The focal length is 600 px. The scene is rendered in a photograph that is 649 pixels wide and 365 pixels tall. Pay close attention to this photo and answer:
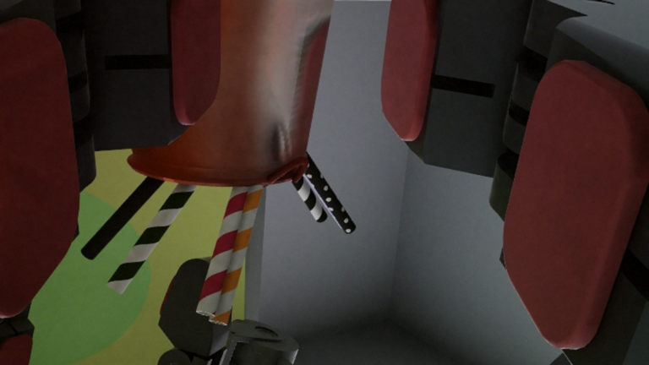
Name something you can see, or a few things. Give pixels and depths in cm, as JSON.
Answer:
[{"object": "orange striped straw", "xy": [242, 243], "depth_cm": 30.1}, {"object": "black dotted straw", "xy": [320, 186], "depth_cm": 38.4}, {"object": "dark green striped straw", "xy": [134, 255], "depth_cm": 30.0}]

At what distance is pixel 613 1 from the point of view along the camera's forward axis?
10.7 cm

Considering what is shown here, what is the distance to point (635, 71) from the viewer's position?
0.067 m

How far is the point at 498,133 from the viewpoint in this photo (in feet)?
0.415

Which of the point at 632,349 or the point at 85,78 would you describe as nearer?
the point at 632,349

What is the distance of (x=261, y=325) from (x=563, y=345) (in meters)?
0.667

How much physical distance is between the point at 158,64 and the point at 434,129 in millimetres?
61

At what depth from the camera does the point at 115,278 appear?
0.975ft

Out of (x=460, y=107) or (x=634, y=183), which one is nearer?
(x=634, y=183)

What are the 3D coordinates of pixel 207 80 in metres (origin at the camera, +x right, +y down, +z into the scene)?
(-0.028, -0.025, 0.145)

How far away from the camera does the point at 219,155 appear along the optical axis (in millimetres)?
303

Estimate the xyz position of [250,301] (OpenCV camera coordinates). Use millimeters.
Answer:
(-106, 170, 862)

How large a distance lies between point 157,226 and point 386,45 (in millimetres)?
191

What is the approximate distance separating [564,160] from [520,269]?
0.064 ft

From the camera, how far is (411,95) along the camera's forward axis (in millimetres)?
133

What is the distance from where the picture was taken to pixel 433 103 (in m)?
0.129

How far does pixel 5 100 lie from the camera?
68 mm

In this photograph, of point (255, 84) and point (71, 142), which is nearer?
point (71, 142)
